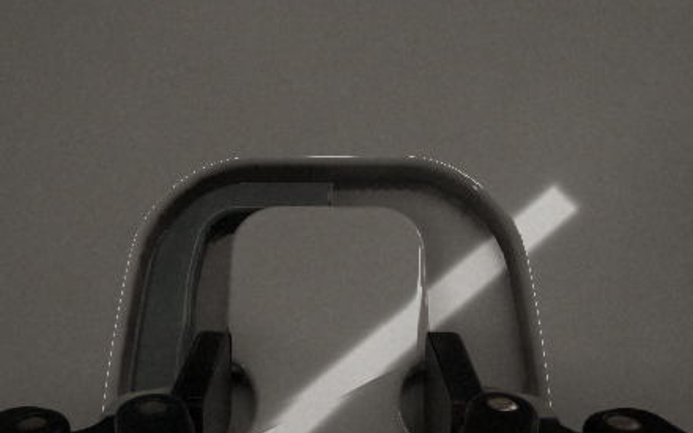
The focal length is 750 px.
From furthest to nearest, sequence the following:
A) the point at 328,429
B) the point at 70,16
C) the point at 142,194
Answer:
the point at 70,16, the point at 142,194, the point at 328,429

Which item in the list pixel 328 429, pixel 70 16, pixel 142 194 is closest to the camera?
pixel 328 429

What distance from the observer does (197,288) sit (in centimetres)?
18.5

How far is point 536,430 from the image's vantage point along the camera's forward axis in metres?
0.118

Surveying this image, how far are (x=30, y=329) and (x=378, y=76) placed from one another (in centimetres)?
11.0

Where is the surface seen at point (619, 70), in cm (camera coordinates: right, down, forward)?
(7.4, -4.0, 20.7)

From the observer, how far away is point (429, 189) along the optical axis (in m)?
0.200

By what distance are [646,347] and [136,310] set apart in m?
0.121

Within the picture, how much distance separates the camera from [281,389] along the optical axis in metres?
0.167

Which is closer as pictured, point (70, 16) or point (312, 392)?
point (312, 392)

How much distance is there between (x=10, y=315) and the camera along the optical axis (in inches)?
6.82

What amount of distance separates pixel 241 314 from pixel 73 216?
5.0 cm

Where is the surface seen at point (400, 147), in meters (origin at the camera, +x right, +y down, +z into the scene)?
(0.014, -0.018, 0.195)

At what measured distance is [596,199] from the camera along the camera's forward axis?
0.189m

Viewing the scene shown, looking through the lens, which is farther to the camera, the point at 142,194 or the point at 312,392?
the point at 142,194

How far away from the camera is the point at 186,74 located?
204mm

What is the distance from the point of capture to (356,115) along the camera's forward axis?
19.9 cm

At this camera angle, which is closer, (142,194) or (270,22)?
(142,194)

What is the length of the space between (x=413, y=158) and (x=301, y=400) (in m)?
0.068

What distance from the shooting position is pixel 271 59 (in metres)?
0.207

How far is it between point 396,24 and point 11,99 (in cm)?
10.7

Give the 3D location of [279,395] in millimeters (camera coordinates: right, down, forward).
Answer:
(-15, 40, 166)

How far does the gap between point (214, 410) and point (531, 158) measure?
10.3 cm
